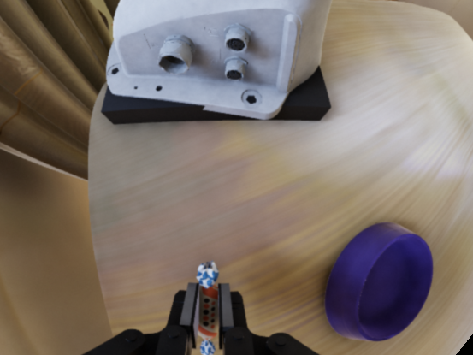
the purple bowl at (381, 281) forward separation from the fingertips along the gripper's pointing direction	1in
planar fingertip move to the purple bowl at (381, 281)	6in right / 2in down
